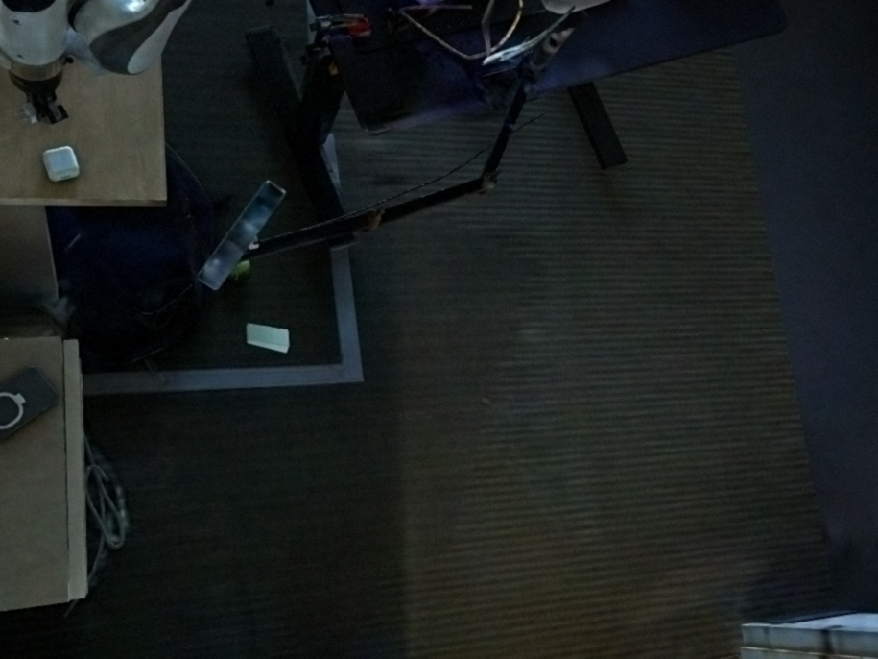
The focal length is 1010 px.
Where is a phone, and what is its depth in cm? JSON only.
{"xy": [32, 395], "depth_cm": 154.9}
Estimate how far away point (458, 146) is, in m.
2.746
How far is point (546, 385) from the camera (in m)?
2.642
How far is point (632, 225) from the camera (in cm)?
287.0
